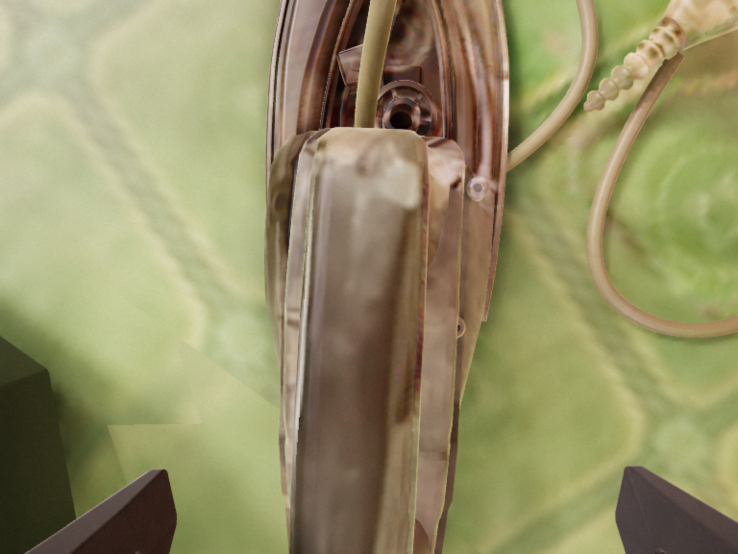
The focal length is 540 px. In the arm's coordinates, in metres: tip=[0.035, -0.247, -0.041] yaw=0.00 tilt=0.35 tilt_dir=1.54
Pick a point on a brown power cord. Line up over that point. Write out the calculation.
Brown power cord: at (684, 30)
Going straight down, the gripper lands at: (391, 468)
Error right in the picture: about 0.119 m
Error up in the picture: about 0.132 m
Picture right, in the arm's axes = (cos(yaw), sin(yaw)) = (cos(0.00), sin(0.00)) = (1.000, 0.000)
Picture up, in the arm's axes = (-sin(yaw), cos(yaw)) = (0.000, 1.000)
Move = error right * picture right + error up * picture up = 0.119 * (1.000, 0.000) + 0.132 * (0.000, 1.000) = (0.119, 0.132) m
Goal = tip + move = (0.035, -0.247) + (0.119, 0.132) = (0.154, -0.115) m
Length of the move = sqrt(0.119^2 + 0.132^2) = 0.178 m
Lined up to begin with (within 0.02 m)? 0.178 >= 0.02, so no
